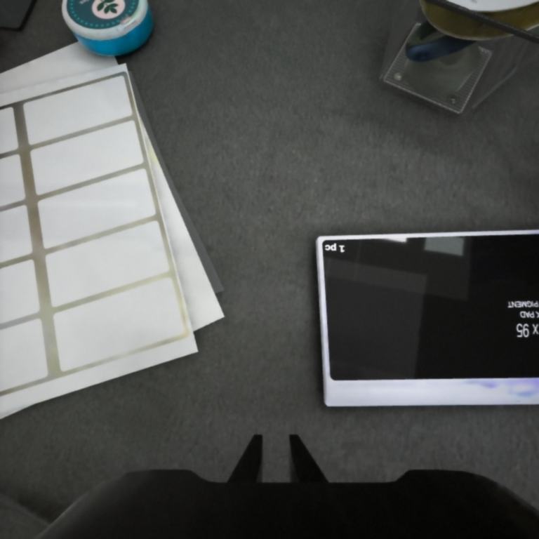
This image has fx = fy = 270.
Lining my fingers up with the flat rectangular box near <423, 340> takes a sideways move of 10.4 centimetres right.
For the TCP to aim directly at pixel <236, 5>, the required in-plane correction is 3.7 centimetres left and 31.5 centimetres up.
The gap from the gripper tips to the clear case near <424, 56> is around 27.7 centimetres.
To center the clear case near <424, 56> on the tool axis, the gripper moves 11.4 centimetres right and 22.1 centimetres up.
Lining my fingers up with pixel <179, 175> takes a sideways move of 8.2 centimetres left.
